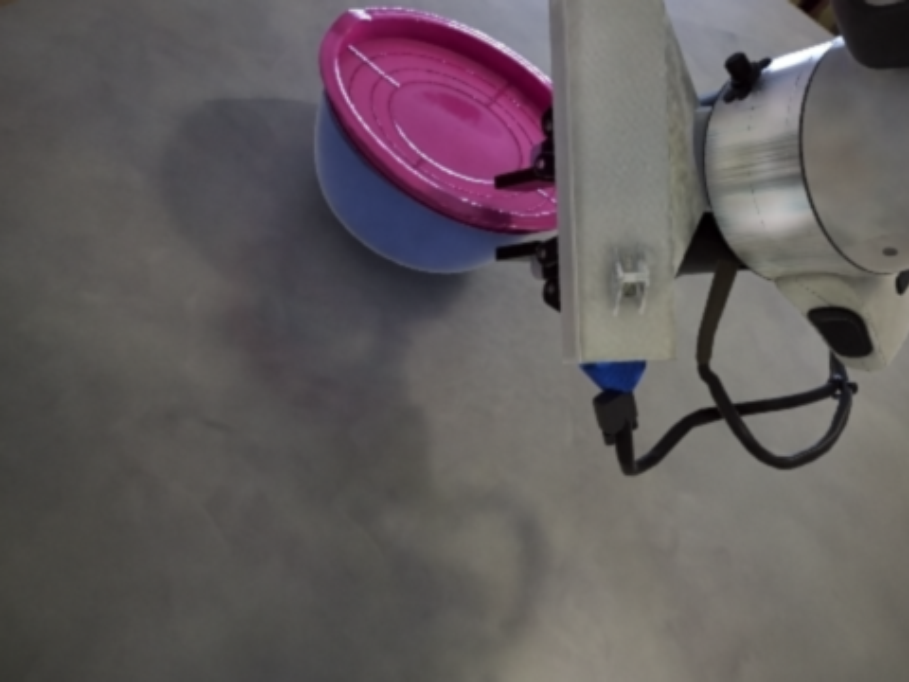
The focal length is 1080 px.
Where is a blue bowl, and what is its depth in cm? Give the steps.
Position in the image: (455, 249)
Edge pixels: (314, 144), (482, 265)
Apparent size = sqrt((482 - 314)^2 + (265 - 144)^2) = 207 px
Actual size ≈ 11.4 cm
Depth = focal length * actual size / apparent size = 1080 * 11.4 / 207 = 59.5 cm
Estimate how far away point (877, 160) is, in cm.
34.9
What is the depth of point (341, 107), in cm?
54.7
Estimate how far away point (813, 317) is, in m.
0.430
